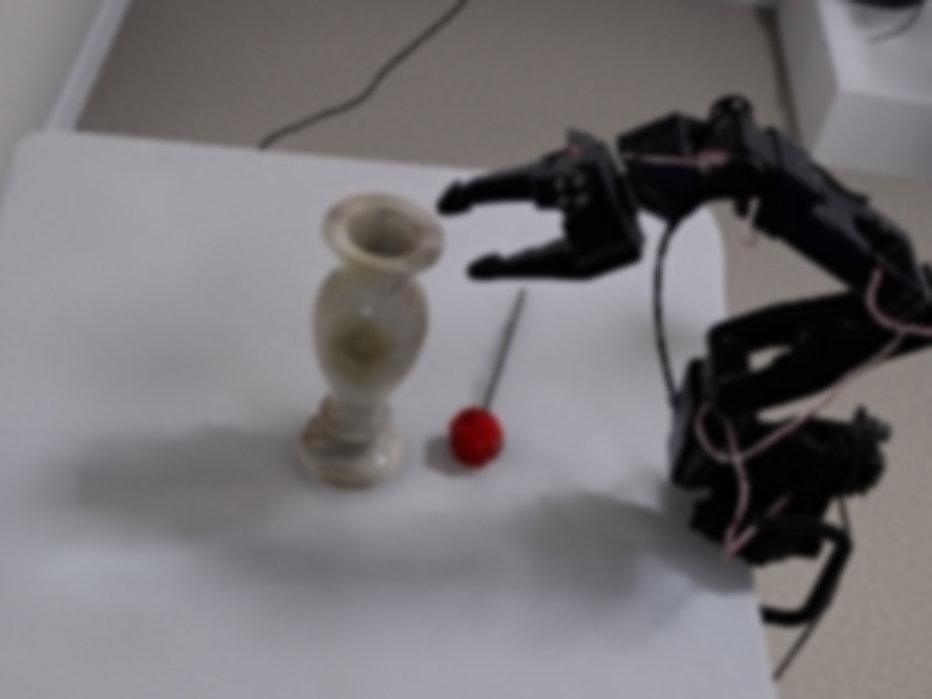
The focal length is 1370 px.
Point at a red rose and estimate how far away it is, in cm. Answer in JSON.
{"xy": [483, 429], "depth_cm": 94.8}
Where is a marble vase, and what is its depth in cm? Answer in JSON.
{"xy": [388, 294], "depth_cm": 82.2}
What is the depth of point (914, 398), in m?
2.260
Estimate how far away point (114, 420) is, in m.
0.951
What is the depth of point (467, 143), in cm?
259.0
